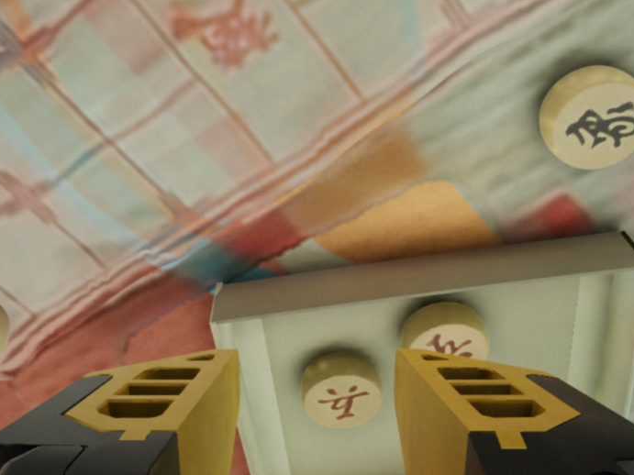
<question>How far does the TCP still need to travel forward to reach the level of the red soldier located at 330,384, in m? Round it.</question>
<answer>Approximately 0.05 m</answer>
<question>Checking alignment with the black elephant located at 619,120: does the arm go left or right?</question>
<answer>Right</answer>
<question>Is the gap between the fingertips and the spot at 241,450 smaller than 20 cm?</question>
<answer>Yes</answer>
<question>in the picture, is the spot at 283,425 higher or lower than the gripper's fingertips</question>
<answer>Lower</answer>
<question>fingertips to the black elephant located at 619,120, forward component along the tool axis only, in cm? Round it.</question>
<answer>Approximately 3 cm</answer>
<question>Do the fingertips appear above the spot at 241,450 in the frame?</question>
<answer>Yes</answer>
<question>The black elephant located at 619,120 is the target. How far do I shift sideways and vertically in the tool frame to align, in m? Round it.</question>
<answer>Right: 0.08 m, then up: 0.05 m</answer>
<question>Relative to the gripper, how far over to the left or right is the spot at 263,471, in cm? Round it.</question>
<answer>Left: 2 cm</answer>
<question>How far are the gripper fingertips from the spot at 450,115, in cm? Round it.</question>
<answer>Approximately 7 cm</answer>
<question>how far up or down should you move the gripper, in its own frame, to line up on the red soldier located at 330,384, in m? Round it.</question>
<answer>Down: 0.04 m</answer>
